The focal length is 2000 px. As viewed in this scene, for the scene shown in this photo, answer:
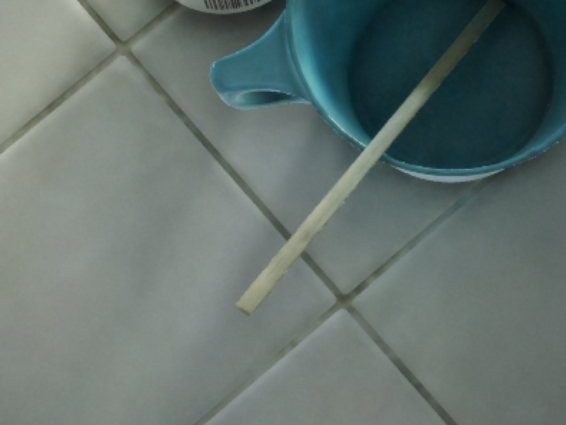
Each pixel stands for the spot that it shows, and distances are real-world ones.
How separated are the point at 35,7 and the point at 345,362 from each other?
158 millimetres

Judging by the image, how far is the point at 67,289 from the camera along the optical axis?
25.01 inches

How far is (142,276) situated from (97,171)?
0.04 meters

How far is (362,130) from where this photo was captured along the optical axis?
0.63m

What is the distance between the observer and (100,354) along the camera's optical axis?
629 millimetres

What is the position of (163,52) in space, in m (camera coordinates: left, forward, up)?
(0.039, 0.653, 0.052)

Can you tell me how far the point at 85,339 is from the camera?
0.63 metres

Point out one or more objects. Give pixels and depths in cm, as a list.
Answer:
- stick [405,112]: 58.2 cm

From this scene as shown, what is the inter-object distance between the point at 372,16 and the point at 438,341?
0.11 metres

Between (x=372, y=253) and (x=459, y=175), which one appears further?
(x=372, y=253)

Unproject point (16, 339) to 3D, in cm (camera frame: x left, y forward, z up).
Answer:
(8.5, 63.2, -4.0)

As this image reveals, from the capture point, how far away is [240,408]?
620 millimetres

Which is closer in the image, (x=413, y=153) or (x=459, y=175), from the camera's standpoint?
(x=459, y=175)

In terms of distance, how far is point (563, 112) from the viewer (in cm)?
60.1

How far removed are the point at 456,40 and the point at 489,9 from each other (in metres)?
0.02

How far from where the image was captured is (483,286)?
624mm

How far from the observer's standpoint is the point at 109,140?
64.7 cm

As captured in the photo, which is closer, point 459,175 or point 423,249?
point 459,175
